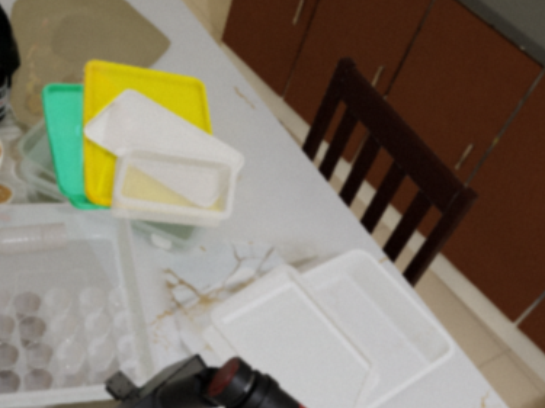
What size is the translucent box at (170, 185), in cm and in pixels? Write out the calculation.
Actual span ≈ 19.6 cm
Opposite edges: (113, 179), (233, 192)
Apparent span = √((233 - 113)² + (192 - 179)²) = 121 px
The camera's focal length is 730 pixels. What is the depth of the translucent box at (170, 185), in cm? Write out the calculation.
Depth = focal length × actual span / apparent span = 730 × 19.6 / 121 = 118.2 cm
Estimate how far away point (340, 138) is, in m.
1.582
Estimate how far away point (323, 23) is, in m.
2.518
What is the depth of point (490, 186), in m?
2.232
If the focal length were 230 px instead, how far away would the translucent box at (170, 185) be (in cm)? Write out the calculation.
Depth = focal length × actual span / apparent span = 230 × 19.6 / 121 = 37.3 cm
